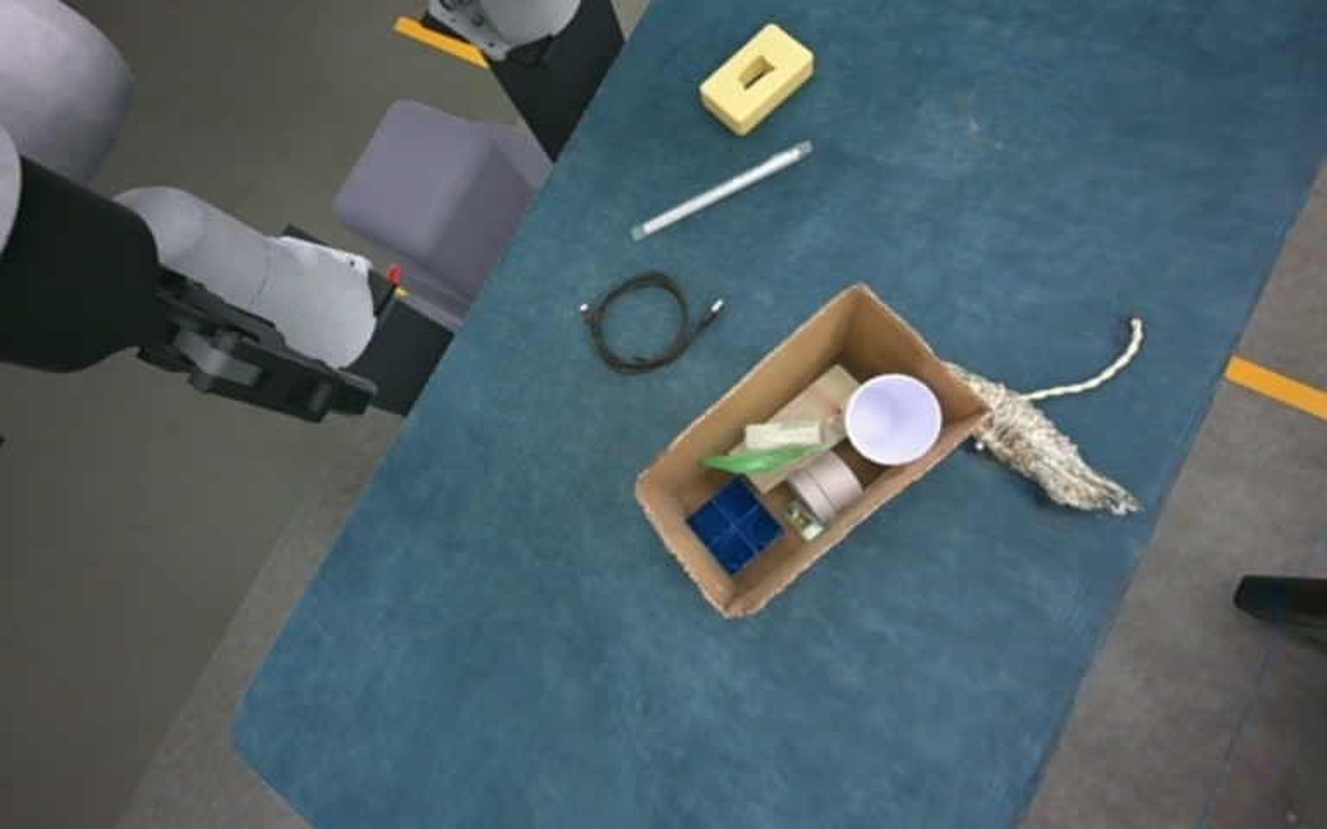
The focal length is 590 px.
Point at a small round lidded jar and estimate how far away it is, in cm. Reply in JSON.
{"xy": [835, 472], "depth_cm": 51.3}
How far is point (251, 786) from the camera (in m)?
1.45
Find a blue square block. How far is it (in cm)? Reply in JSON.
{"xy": [721, 529], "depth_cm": 57.4}
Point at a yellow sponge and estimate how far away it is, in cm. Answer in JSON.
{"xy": [736, 114], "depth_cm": 63.9}
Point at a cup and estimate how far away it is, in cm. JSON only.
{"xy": [880, 425], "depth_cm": 53.5}
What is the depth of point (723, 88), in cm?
65.0
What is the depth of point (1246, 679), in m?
1.07
